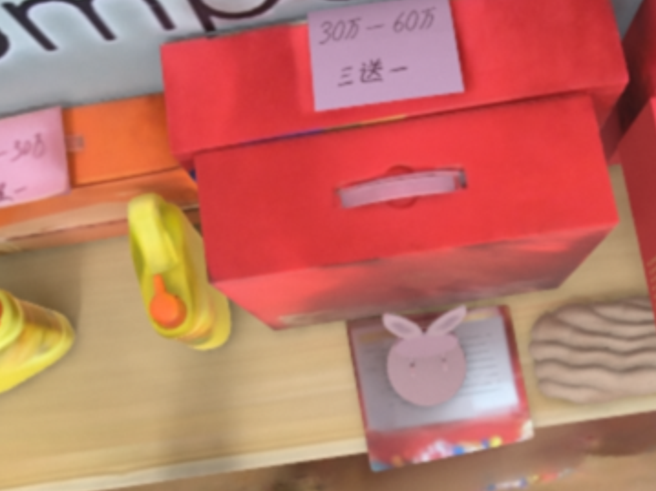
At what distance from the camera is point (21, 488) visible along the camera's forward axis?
110.1 cm

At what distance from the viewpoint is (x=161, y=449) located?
1092 mm

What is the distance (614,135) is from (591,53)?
0.963 feet

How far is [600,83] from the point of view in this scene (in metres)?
0.763

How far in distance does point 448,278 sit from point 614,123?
30.6cm

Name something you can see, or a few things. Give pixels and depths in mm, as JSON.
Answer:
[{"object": "pink price card", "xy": [28, 165], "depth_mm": 914}, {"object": "red box", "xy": [430, 203], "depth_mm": 763}]

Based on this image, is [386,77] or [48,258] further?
[48,258]

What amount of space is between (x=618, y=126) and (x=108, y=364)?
0.684 meters

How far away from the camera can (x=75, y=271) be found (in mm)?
1153

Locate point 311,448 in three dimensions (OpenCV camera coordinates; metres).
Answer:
(-0.020, 0.245, 1.073)

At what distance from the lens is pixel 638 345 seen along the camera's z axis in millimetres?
1031

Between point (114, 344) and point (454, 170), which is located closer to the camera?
point (454, 170)

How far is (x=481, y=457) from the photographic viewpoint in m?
1.723

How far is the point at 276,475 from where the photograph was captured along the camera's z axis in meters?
1.758

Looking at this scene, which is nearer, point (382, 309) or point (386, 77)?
point (386, 77)

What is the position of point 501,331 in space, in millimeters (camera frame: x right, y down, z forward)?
(212, 104, 1075)

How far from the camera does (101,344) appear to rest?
112.8cm

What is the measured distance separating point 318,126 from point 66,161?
0.286 meters
